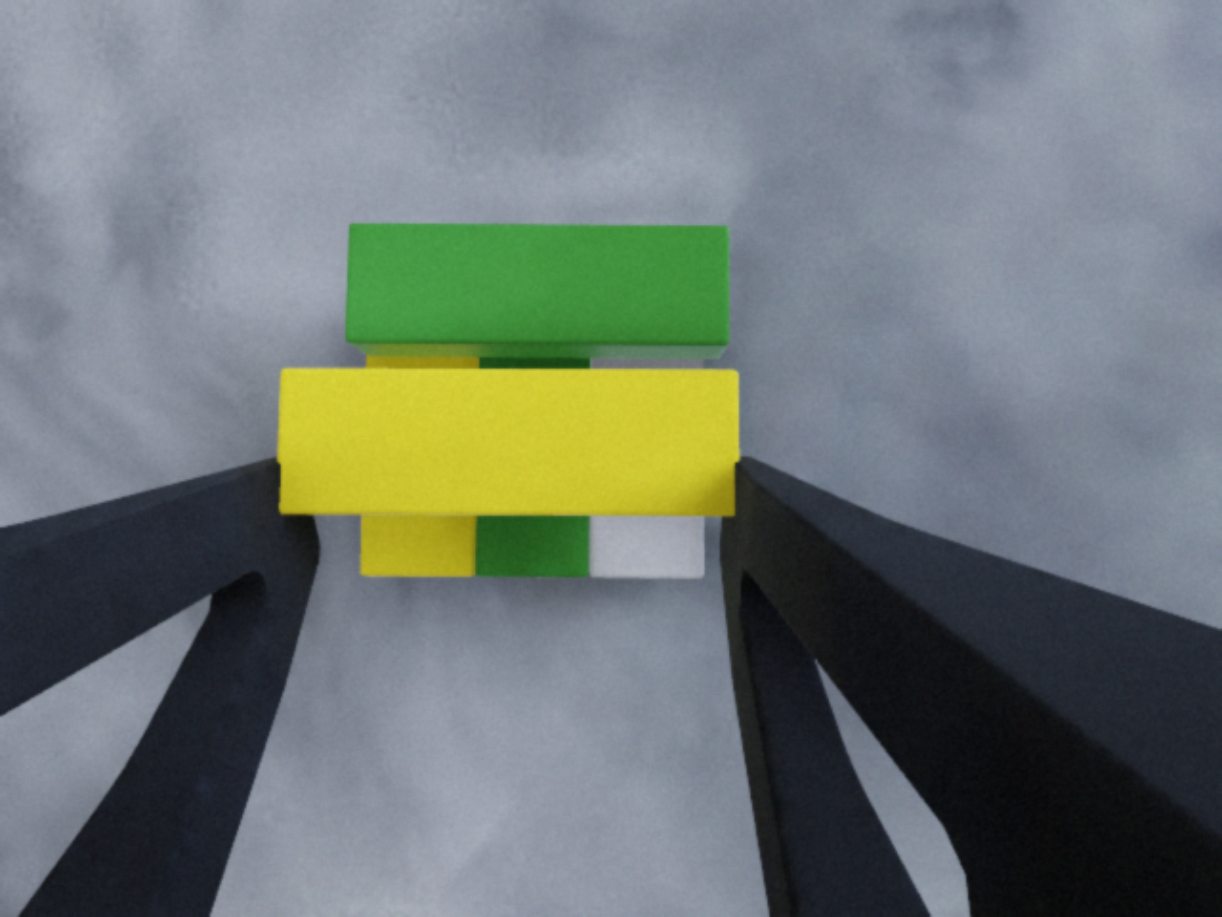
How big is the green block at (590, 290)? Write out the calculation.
Actual span ~ 5.1 cm
Opposite edges: (347, 289), (728, 292)
Span in pixels = sqrt((728 - 347)**2 + (292 - 289)**2) = 381 px
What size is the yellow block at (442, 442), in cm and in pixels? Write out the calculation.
Actual span ~ 5.1 cm
Opposite edges: (279, 442), (738, 442)
Span in pixels = 738 - 279 = 459 px
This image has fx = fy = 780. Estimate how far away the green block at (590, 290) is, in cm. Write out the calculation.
Depth = focal length * actual span / span in pixels = 780 * 5.1 / 381 = 10.4 cm
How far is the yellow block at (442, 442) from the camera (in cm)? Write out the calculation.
Depth = focal length * actual span / span in pixels = 780 * 5.1 / 459 = 8.7 cm
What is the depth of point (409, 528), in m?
0.11
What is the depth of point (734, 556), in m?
0.09
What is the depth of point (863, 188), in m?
0.15
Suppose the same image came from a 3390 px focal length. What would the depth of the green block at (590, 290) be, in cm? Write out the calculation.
Depth = focal length * actual span / span in pixels = 3390 * 5.1 / 381 = 45.4 cm
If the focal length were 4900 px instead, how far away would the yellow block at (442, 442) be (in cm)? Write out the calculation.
Depth = focal length * actual span / span in pixels = 4900 * 5.1 / 459 = 54.4 cm
